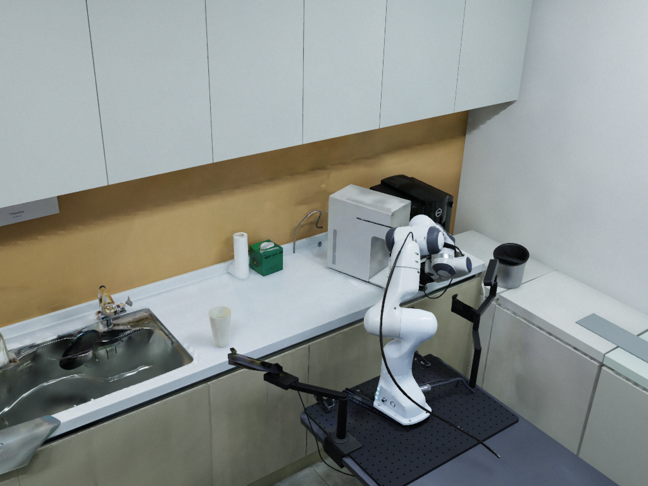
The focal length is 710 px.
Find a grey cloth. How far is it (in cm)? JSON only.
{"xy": [33, 431], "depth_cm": 230.1}
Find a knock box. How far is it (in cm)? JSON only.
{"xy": [504, 250], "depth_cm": 355.2}
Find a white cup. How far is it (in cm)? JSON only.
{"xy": [221, 338], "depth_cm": 272.9}
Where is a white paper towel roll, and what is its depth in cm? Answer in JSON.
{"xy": [240, 271], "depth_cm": 321.4}
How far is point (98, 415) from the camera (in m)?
2.437
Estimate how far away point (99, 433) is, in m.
2.482
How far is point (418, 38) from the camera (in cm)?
305.5
